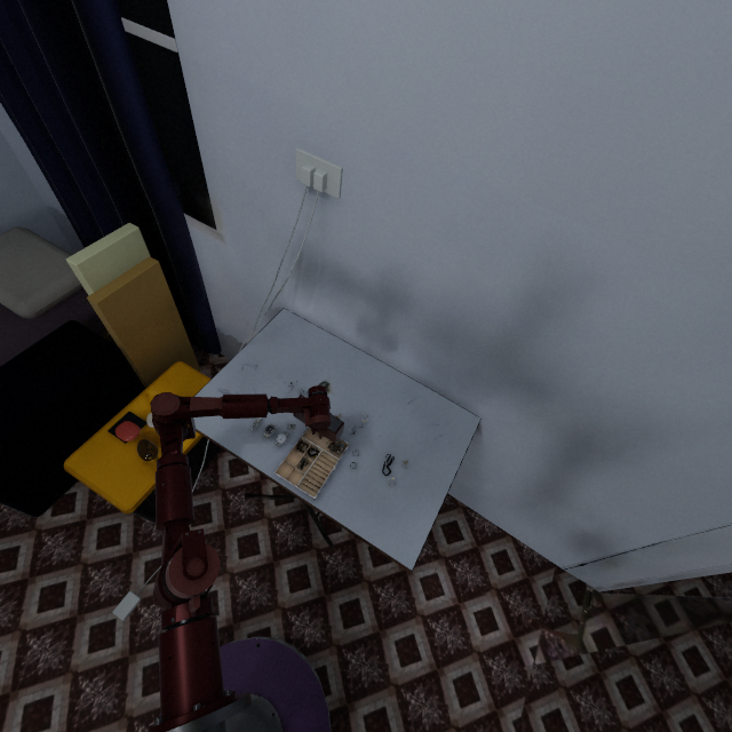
Input: How far is it from the point at (653, 554) over to the point at (315, 76) in m? Just the number.
Output: 1.91
Input: Of the two, the point at (394, 430) and the point at (228, 307), which one is farther back?
Output: point at (228, 307)
Input: depth of the point at (315, 76)
Measure in m. Just the number.
Output: 0.91
Input: how far the point at (721, 197) from the jewelry tray seen at (286, 474)
Measure in m. Just the number.
Output: 1.23
